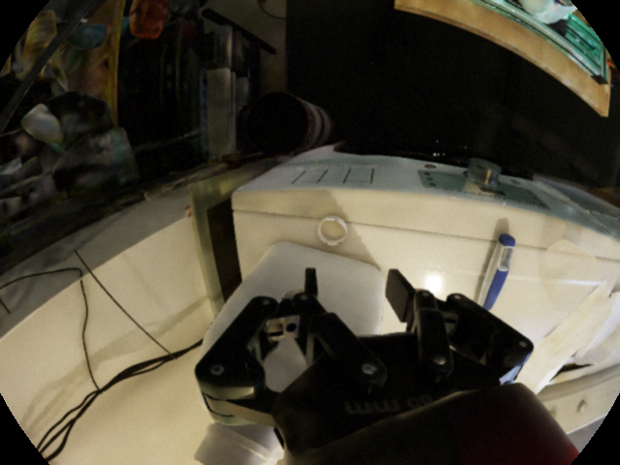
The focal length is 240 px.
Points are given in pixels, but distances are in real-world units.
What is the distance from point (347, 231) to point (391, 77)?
1.107 meters

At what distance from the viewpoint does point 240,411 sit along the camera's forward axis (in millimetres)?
62

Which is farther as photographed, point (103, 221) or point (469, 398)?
point (103, 221)

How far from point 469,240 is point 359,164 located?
0.618 feet

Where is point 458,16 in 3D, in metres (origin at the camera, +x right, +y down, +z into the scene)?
(0.296, -0.430, 0.273)

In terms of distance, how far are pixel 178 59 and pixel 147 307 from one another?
0.653 m

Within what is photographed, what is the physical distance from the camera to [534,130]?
2.681 feet

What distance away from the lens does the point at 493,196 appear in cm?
22.9

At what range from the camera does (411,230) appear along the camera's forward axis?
0.256 metres

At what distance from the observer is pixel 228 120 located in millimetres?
716

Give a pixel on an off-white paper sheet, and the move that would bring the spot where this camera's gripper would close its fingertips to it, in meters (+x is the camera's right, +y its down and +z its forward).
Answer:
(552, 352), offset (0.429, 0.193, 0.077)

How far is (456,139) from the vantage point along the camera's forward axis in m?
1.005

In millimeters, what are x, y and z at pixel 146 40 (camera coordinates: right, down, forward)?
(-418, -493, 372)

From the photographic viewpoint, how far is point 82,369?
0.172m

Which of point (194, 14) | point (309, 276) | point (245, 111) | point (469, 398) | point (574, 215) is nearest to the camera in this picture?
point (469, 398)

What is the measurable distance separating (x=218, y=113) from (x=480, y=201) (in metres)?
0.779

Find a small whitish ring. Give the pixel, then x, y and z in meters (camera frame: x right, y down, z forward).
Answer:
(327, 226), at (0.021, -0.007, 0.281)

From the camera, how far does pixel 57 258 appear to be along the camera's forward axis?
215mm

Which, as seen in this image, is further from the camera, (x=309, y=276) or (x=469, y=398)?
(x=309, y=276)
